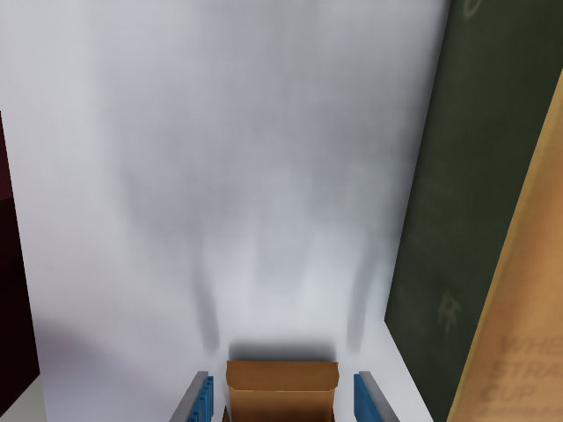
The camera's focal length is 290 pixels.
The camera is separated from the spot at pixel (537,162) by 7.5 cm.
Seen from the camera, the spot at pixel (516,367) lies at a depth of 9.8 cm.
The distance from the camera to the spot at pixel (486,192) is 9.1 cm.
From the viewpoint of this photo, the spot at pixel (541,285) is 8.7 cm away.
